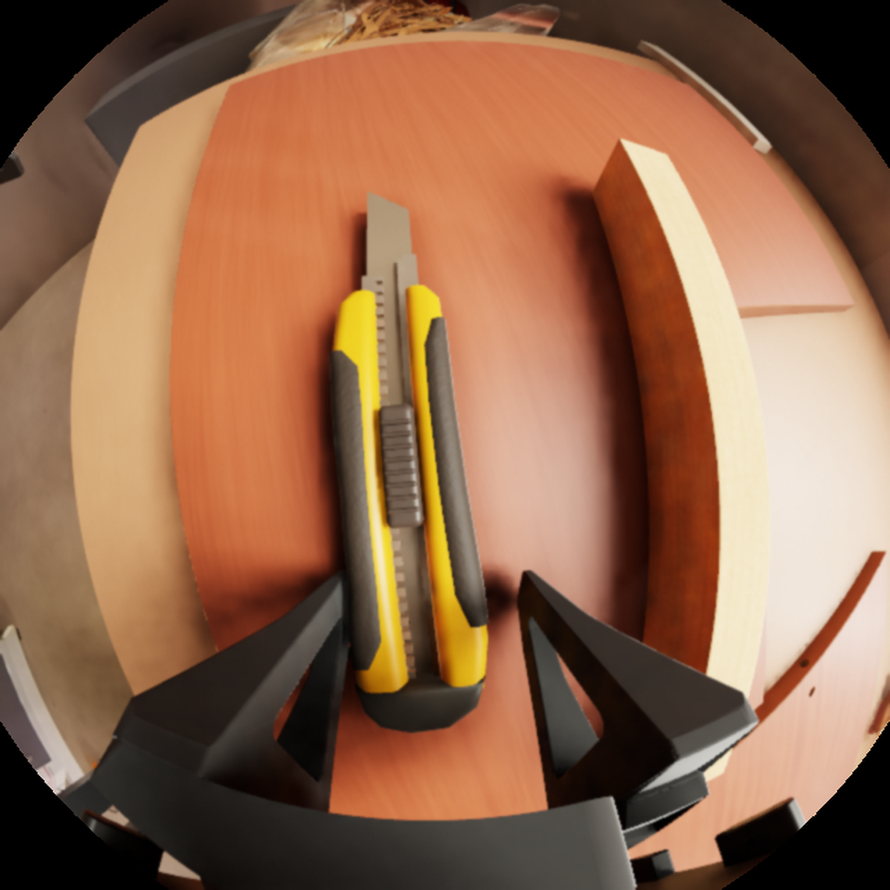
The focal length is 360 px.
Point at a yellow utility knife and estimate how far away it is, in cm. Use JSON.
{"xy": [408, 505], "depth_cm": 9.4}
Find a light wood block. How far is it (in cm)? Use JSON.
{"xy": [655, 239], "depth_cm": 10.1}
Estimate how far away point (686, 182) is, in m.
0.154
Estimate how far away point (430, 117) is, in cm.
15.0
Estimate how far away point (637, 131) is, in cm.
16.2
